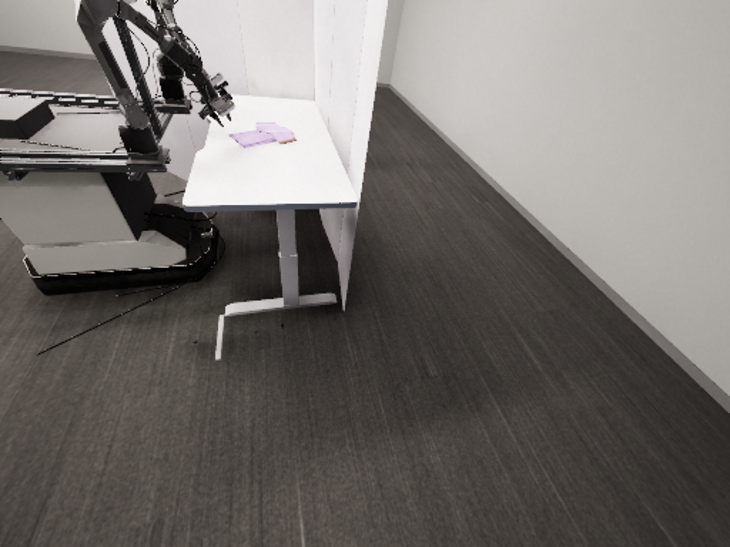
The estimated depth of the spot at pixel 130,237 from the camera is 138 centimetres.
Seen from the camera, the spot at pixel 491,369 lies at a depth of 149 centimetres.
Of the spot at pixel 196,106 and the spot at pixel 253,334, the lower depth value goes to the spot at pixel 253,334.
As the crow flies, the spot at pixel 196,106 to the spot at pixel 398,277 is 166 centimetres.
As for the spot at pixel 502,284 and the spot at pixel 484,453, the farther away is the spot at pixel 502,284.
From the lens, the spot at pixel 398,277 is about 187 centimetres away.
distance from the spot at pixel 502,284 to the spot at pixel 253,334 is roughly 159 centimetres
